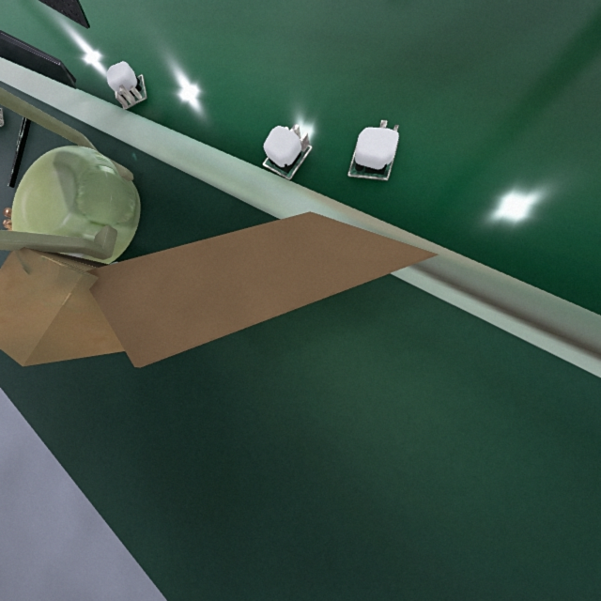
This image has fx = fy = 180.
### distance from camera to the surface at [449, 75]?
a: 17.1 centimetres b: 10.3 centimetres c: 3.8 centimetres d: 6.3 centimetres
a: 17.1 centimetres

### Is it more than 30 centimetres from the camera to the brown cardboard box at [156, 319]?
a: Yes b: No
b: No

### Give the depth of the black tweezers at [21, 140] relative to the camera.
a: 17.2 centimetres b: 46.5 centimetres c: 28.3 centimetres d: 10.5 centimetres
c: 28.3 centimetres

### What's the distance to the surface at [551, 192] from the camera position?
a: 14.5 centimetres b: 9.0 centimetres
a: 14.5 centimetres

### What depth would a depth sensor at the camera report for the pale green desk fan at [69, 221]?
a: 10.0 centimetres b: 5.3 centimetres c: 18.9 centimetres d: 35.6 centimetres
c: 18.9 centimetres

### How much distance lies between the black tweezers at [21, 140] and the pale green desk fan at [69, 221], point to point?
a: 53.7 centimetres b: 27.8 centimetres
b: 27.8 centimetres

